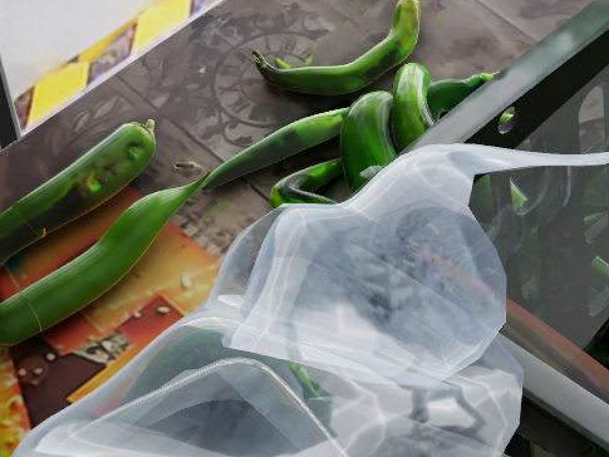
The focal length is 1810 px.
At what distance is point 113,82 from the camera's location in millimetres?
1067

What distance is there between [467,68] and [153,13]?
3.618 feet

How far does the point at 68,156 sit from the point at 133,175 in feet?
0.160

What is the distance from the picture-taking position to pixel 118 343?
3.134 ft

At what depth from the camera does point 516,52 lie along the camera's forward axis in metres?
1.067

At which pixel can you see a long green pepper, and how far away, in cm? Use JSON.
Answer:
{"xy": [146, 224], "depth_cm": 97.3}

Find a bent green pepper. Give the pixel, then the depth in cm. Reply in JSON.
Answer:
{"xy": [407, 10], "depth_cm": 106.9}

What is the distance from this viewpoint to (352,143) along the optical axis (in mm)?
994

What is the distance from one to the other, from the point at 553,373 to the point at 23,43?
1.560 meters

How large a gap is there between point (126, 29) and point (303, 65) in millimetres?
1065

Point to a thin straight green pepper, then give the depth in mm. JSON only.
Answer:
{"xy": [288, 145], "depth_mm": 1015}

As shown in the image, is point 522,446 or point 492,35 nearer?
point 522,446

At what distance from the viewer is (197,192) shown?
1014 mm

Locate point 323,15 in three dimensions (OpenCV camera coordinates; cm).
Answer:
(1.1, -12.9, 109.2)

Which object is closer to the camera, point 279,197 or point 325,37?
point 279,197

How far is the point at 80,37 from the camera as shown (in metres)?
2.100

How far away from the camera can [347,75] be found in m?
1.043

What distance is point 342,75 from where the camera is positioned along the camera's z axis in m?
1.043

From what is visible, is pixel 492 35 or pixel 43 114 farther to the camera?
pixel 43 114

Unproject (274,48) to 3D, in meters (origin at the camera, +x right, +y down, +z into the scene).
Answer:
(-0.018, -0.107, 1.078)
